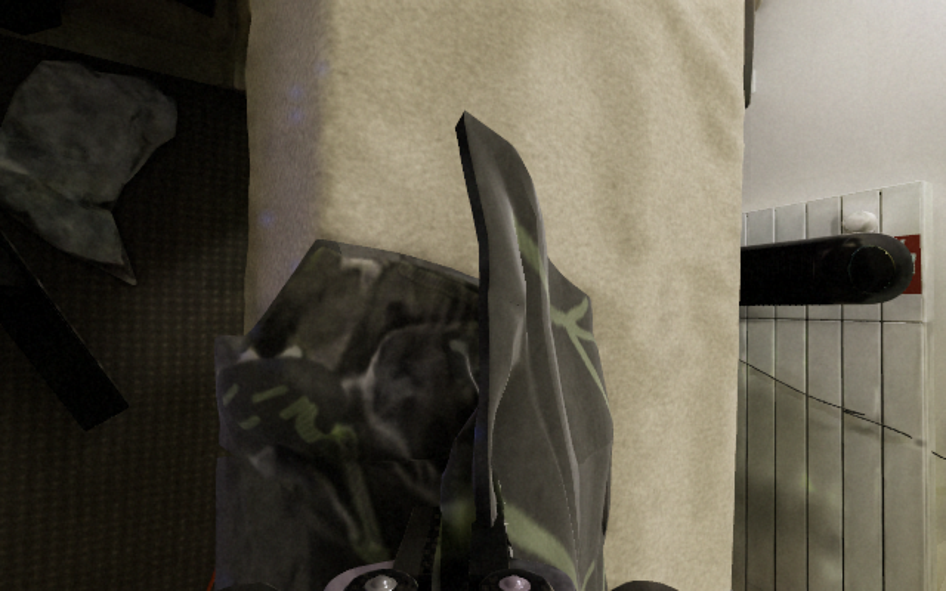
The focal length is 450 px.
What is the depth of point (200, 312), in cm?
106.8
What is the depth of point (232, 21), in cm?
74.5
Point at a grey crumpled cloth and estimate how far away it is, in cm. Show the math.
Position in the image: (59, 132)
Edge pixels: (57, 248), (103, 72)
Size in the image = √((103 - 57)² + (248 - 72)²) = 182 px
Actual size ≈ 39.0 cm
Distance from the camera = focal length × actual size / size in the image = 450 × 39.0 / 182 = 96.4 cm
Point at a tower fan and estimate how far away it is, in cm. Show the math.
Position in the image: (877, 277)
Edge pixels: (824, 236), (827, 305)
Size in the image = √((827 - 824)² + (305 - 236)²) = 69 px
Actual size ≈ 13.8 cm
Distance from the camera = focal length × actual size / size in the image = 450 × 13.8 / 69 = 90.0 cm
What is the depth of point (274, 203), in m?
0.335
